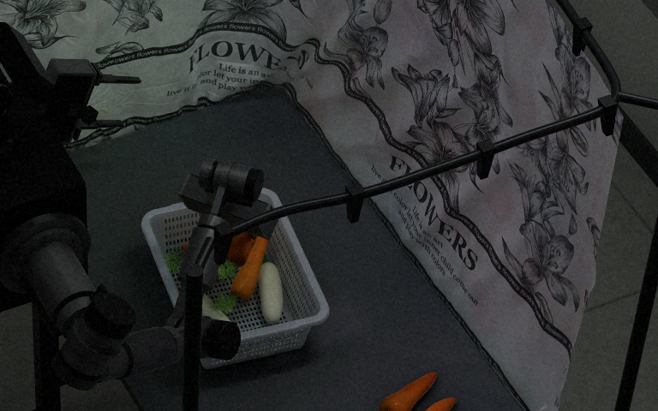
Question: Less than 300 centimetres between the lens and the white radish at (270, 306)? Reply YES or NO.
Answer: NO

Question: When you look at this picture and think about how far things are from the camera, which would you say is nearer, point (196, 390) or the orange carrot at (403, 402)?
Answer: point (196, 390)

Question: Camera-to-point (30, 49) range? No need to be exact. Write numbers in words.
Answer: three hundred eighty-nine centimetres

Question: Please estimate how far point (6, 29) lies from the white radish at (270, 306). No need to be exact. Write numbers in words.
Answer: eighty-four centimetres

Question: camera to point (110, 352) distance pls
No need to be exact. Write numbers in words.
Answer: three hundred seventy-eight centimetres

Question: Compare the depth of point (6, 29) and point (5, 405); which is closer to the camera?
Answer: point (6, 29)

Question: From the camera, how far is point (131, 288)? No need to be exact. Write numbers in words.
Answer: four hundred fifty-five centimetres

